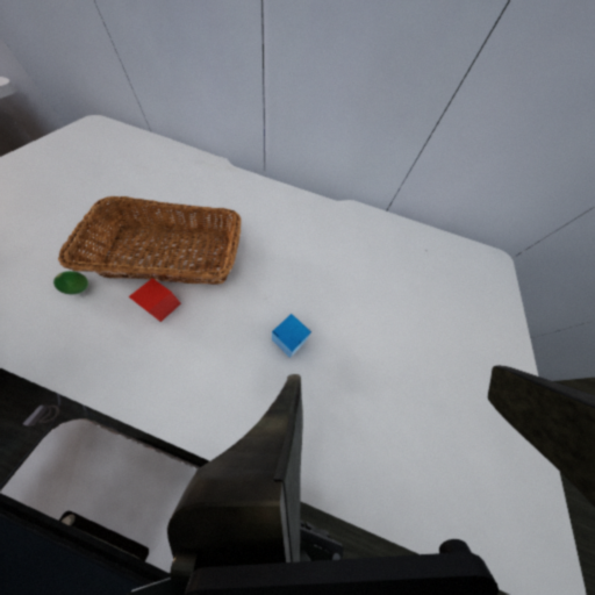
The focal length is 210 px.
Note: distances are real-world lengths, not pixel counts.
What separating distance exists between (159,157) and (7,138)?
116.9 centimetres

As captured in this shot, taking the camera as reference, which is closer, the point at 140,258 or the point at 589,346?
the point at 140,258

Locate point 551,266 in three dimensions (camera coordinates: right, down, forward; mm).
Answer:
(739, -90, 604)

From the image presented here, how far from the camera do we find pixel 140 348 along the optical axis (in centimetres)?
36.8

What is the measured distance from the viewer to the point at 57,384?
1.081ft

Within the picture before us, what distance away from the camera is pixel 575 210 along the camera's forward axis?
1.578ft

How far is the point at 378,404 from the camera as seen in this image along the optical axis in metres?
0.37

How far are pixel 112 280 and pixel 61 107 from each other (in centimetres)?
83.3

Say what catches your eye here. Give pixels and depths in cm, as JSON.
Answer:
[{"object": "brown wicker basket", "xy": [121, 221], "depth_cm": 46.4}, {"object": "red cube", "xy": [165, 303], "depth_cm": 37.7}, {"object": "blue block", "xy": [293, 334], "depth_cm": 36.2}, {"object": "green ball", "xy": [61, 281], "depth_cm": 36.6}]

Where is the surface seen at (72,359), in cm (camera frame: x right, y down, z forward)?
(-37.7, 10.4, 34.8)

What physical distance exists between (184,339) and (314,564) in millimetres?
409

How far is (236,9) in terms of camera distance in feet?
1.33

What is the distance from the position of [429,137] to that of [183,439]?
2.474 ft

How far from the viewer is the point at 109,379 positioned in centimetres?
34.1

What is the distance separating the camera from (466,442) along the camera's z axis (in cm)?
35.8

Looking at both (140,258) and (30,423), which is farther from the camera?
(30,423)

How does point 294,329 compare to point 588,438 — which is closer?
point 588,438

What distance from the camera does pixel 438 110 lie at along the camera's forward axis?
42.4 centimetres
